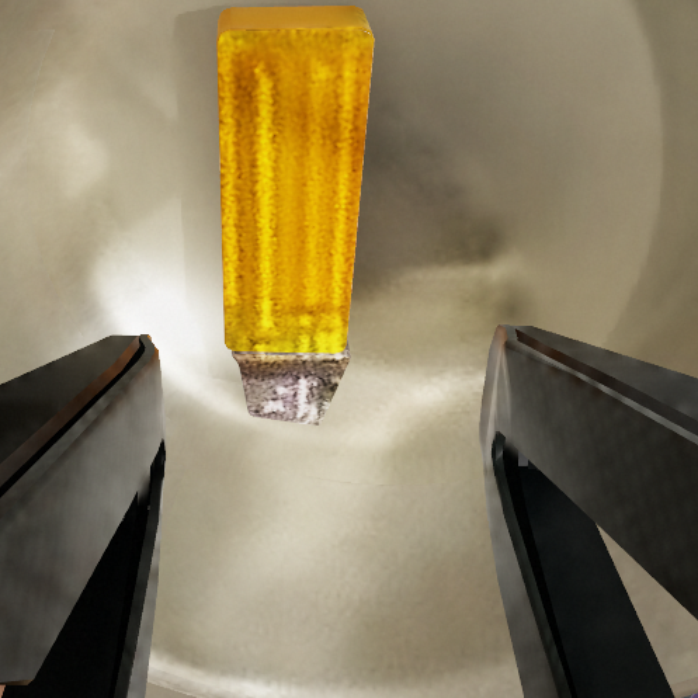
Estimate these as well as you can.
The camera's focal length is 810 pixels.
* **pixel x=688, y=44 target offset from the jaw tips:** 6.1 cm to the right; 2.4 cm up; 6.4 cm forward
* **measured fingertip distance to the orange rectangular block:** 6.0 cm
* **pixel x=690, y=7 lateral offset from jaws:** 5.9 cm to the right
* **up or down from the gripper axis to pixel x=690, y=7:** up
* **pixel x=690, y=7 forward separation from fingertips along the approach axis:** 6.3 cm
